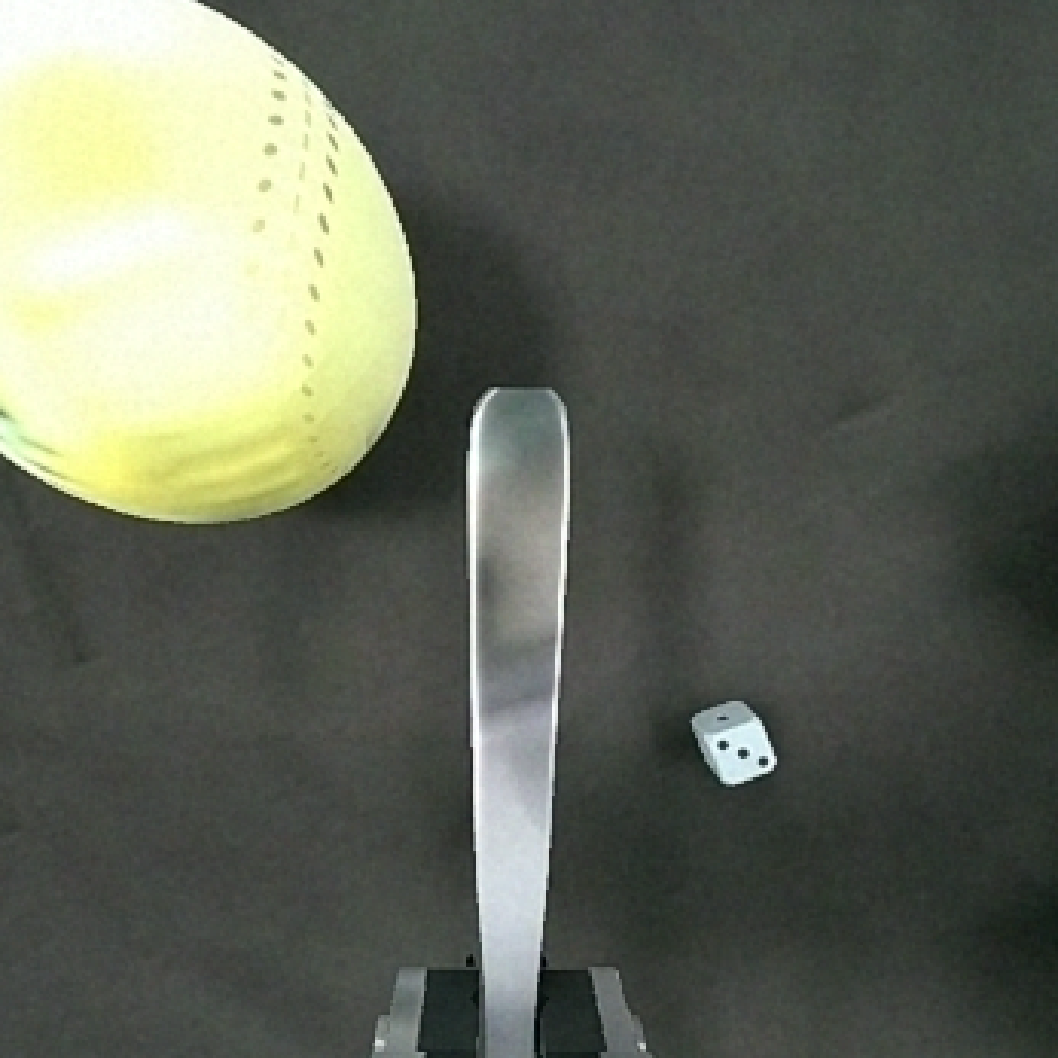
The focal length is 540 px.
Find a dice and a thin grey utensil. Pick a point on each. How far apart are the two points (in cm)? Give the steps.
Dice: pixel (748, 757), depth: about 14.8 cm
Thin grey utensil: pixel (507, 705), depth: about 9.0 cm
Offset in the image plane: about 7.5 cm
Depth offset = 14.8 - 9.0 = 5.8 cm
Total distance = sqrt(offset in the image plane^2 + depth offset^2) = sqrt(7.5^2 + 5.8^2) = 9.5 cm
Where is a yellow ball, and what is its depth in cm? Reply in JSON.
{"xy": [251, 324], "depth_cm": 8.2}
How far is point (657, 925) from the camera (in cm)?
17.3
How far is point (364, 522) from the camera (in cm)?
16.5
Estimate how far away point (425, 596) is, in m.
0.167
